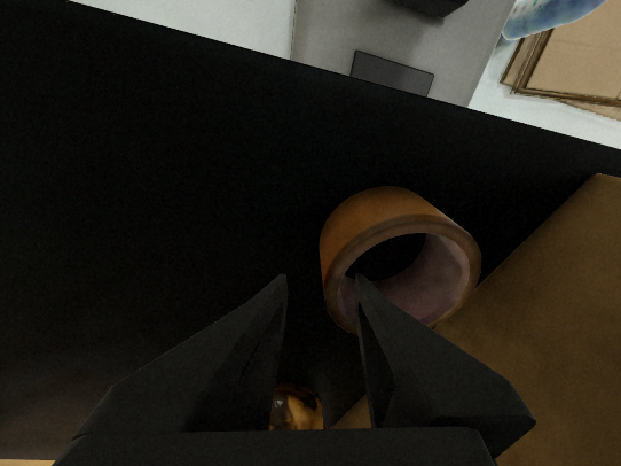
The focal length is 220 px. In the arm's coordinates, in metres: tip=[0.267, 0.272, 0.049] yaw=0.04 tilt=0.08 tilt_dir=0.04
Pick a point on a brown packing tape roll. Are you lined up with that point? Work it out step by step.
Brown packing tape roll: at (450, 278)
Where the gripper would land: (317, 244)
Gap right in the picture ≈ 0.078 m
Gap up in the picture ≈ -0.005 m
Picture right, in the arm's axes = (cos(yaw), sin(yaw)) = (cos(0.04), sin(0.04)) = (0.999, 0.040)
Picture up, in the arm's axes = (-sin(yaw), cos(yaw)) = (-0.040, 0.999)
Move = gap right × picture right + gap up × picture up = 0.078 × (0.999, 0.040) + (-0.005) × (-0.040, 0.999) = (0.078, -0.002) m
Target = tip + move = (0.267, 0.272) + (0.078, -0.002) = (0.345, 0.270) m
Distance to move = √(0.078² + (-0.002)²) = 0.078 m
Lined up (within 0.02 m)? 0.078 ≥ 0.02, so no
